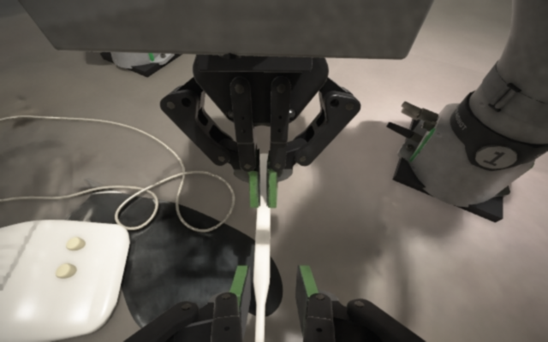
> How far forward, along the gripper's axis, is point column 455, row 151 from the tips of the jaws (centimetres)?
About 19.1 cm.
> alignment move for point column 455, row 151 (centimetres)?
27.4 cm to the right and 10.3 cm up.
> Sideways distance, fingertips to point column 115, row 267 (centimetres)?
22.0 cm to the left.
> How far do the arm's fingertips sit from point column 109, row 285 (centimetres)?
About 27.3 cm.
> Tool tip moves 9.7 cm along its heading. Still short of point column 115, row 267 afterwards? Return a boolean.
True
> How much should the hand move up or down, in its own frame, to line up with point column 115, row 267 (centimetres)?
5.9 cm down.
